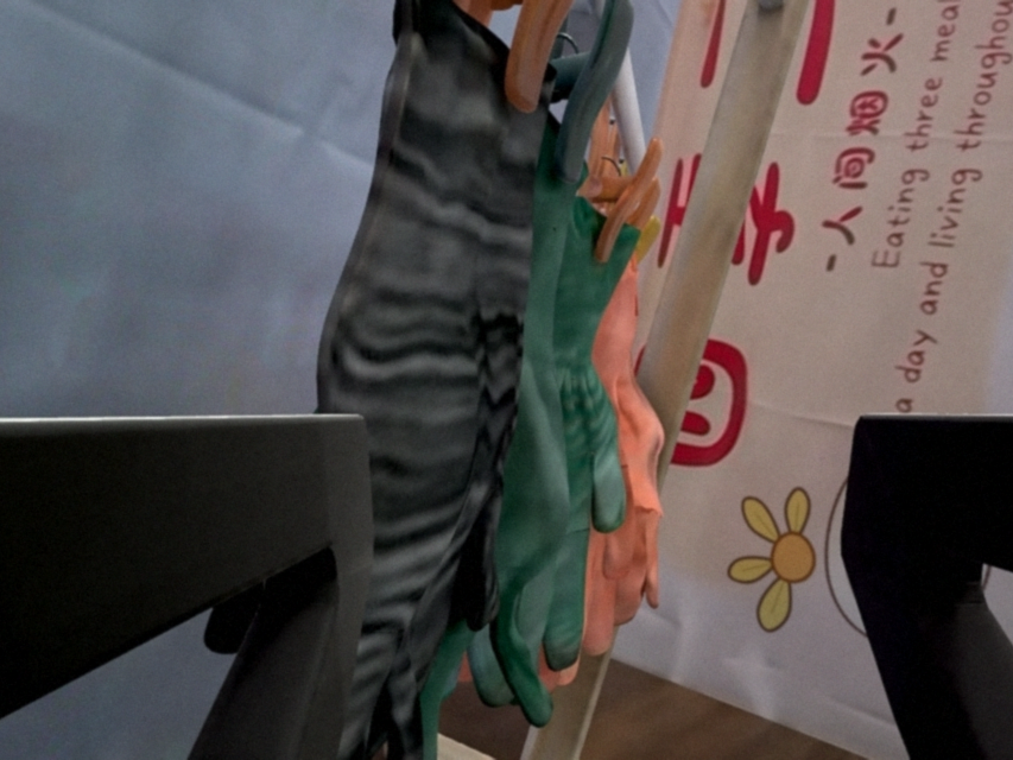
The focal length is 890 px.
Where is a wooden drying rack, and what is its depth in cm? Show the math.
Pixel: (772, 20)
Endpoints: (679, 232), (734, 249)
Apparent span = sqrt((734 - 679)^2 + (249 - 232)^2) = 58 px
Real span ≈ 3.0 cm
Depth = focal length * real span / apparent span = 890 * 3.0 / 58 = 46.0 cm
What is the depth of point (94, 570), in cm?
3.4
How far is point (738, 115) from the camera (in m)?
0.452
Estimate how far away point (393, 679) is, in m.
0.175
